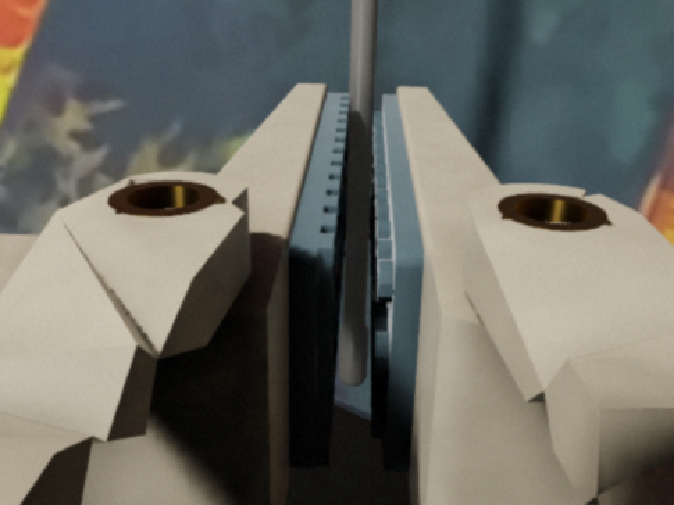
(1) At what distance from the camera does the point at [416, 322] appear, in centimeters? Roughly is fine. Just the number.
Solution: 5
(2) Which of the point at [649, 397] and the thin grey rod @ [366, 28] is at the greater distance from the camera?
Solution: thin grey rod @ [366, 28]
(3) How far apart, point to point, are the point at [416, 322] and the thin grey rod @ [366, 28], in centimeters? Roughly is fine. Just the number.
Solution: 5
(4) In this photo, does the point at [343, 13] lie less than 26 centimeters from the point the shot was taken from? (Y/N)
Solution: Y
